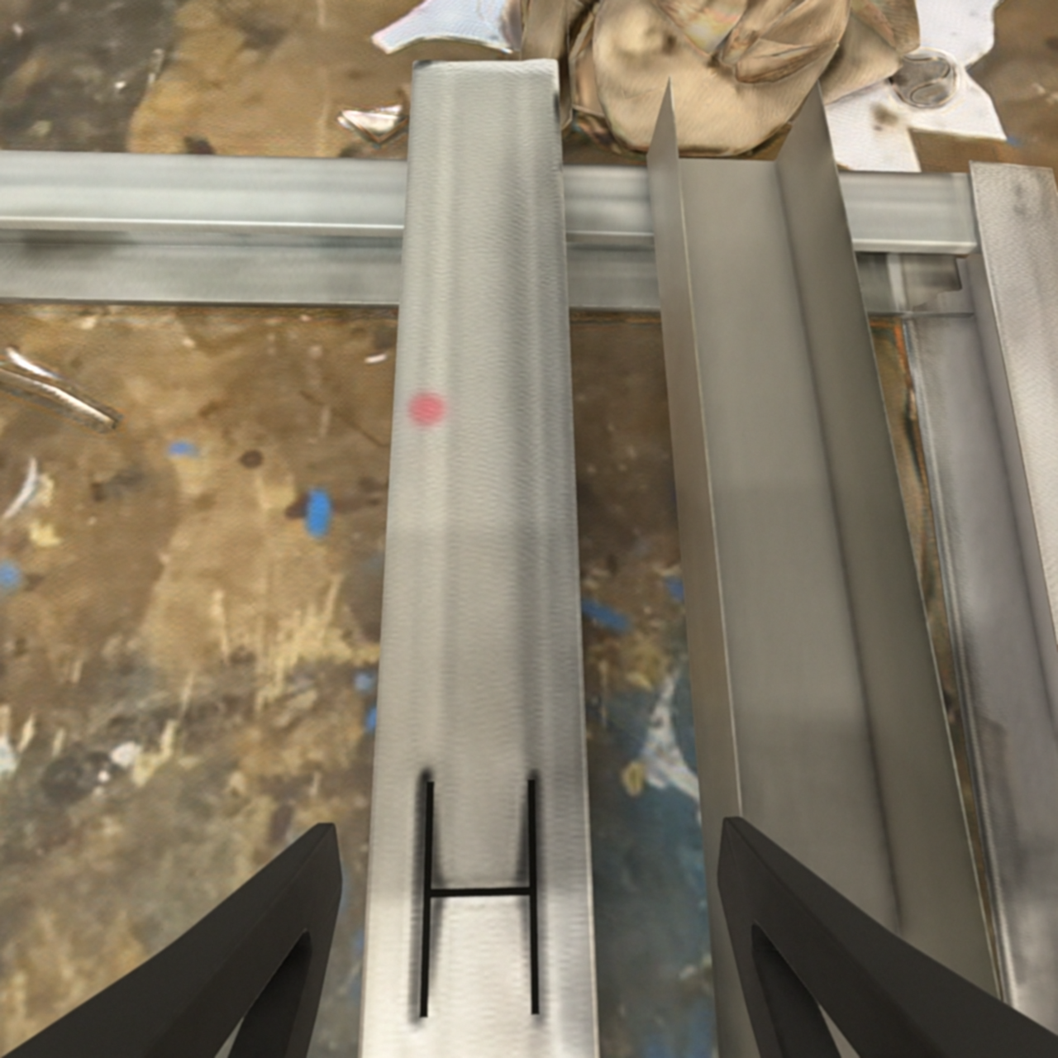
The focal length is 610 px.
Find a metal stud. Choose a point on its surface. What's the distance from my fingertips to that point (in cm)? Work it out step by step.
Where the fingertips would meet: at (530, 849), depth ≈ 10.1 cm
Metal stud: at (474, 670), depth ≈ 15.0 cm
Ahead = object depth - fingertip depth = 15.0 - 10.1 = 4.9 cm
Right of the fingertips ≈ -1.4 cm
Down from the fingertips ≈ -1.8 cm
Distance = sqrt(ahead^2 + right^2 + down^2) = sqrt(4.9^2 + (-1.4)^2 + (-1.8)^2) = 5.4 cm
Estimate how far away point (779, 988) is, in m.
0.084
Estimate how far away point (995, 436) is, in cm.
26.9
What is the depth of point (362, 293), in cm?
28.5
